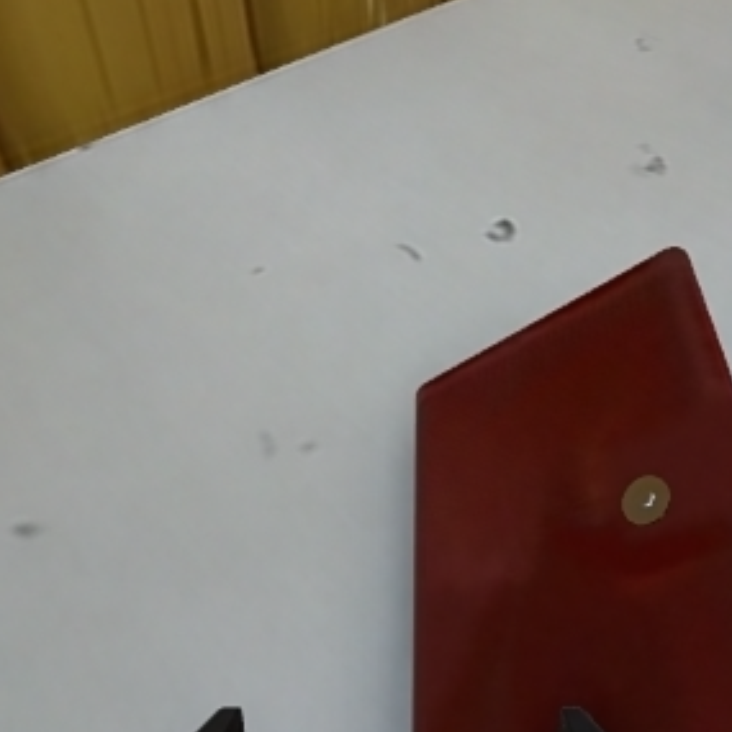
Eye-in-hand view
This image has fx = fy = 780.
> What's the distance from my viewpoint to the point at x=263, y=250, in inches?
Looks like 10.6 in.
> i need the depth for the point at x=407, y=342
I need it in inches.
Maybe 9.3 in.
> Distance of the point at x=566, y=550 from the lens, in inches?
That's 5.5 in.
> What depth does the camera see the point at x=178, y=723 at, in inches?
6.6 in, roughly.
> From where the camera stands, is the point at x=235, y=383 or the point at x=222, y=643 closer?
It looks like the point at x=222, y=643 is nearer.
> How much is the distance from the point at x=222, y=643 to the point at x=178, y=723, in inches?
They're about 0.7 in apart.
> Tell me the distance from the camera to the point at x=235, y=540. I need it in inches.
Roughly 7.7 in from the viewpoint.
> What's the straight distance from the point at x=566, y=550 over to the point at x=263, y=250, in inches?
6.5 in
